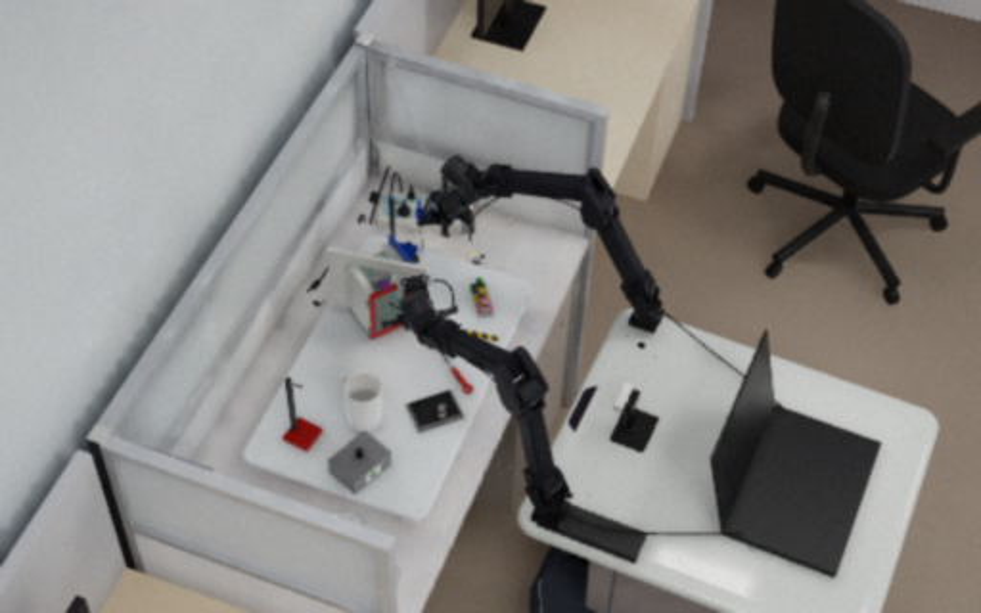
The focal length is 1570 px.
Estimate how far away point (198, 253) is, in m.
3.479
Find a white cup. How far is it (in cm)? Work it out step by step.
Pixel: (368, 408)
Edge pixels: (344, 401), (381, 401)
Size in the image = 381 - 344 = 37 px
True size ~ 8.0 cm
Distance = focal length * true size / size in the image = 1570 * 8.0 / 37 = 339.5 cm
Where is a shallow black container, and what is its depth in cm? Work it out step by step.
Pixel: (428, 414)
Edge pixels: (412, 418), (457, 403)
Size in the image = sqrt((457 - 412)**2 + (418 - 403)**2) = 47 px
True size ~ 11.0 cm
Distance = focal length * true size / size in the image = 1570 * 11.0 / 47 = 367.4 cm
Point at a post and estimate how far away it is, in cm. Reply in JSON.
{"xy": [305, 437], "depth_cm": 351.1}
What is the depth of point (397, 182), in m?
4.111
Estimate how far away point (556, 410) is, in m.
4.521
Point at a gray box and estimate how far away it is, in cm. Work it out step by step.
Pixel: (347, 464)
Edge pixels: (338, 480), (381, 444)
Size in the image = sqrt((381 - 338)**2 + (480 - 444)**2) = 56 px
True size ~ 12.3 cm
Distance = focal length * true size / size in the image = 1570 * 12.3 / 56 = 344.8 cm
